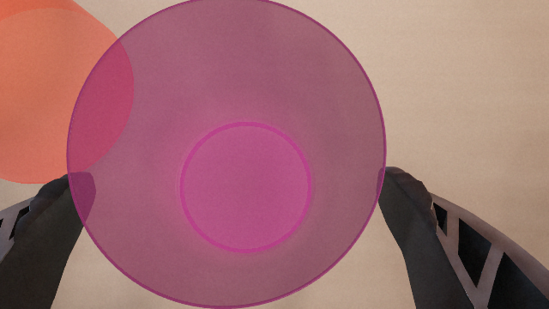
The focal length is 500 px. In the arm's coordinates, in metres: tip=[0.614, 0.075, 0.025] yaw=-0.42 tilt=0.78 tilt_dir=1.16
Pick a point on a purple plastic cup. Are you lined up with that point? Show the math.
Purple plastic cup: at (289, 167)
Going straight down, the gripper lands at: (248, 210)
Gap right in the picture: about 0.016 m
Gap up in the picture: about 0.017 m
Picture right, in the arm's axes = (cos(yaw), sin(yaw)) = (cos(-0.42), sin(-0.42)) = (0.913, -0.408)
Picture up, in the arm's axes = (-sin(yaw), cos(yaw)) = (0.408, 0.913)
Move = gap right * picture right + gap up * picture up = 0.016 * (0.913, -0.408) + 0.017 * (0.408, 0.913) = (0.022, 0.009) m
Goal = tip + move = (0.614, 0.075) + (0.022, 0.009) = (0.636, 0.084) m
Length of the move = sqrt(0.022^2 + 0.009^2) = 0.024 m
Lined up (within 0.02 m)? 0.024 >= 0.02, so no
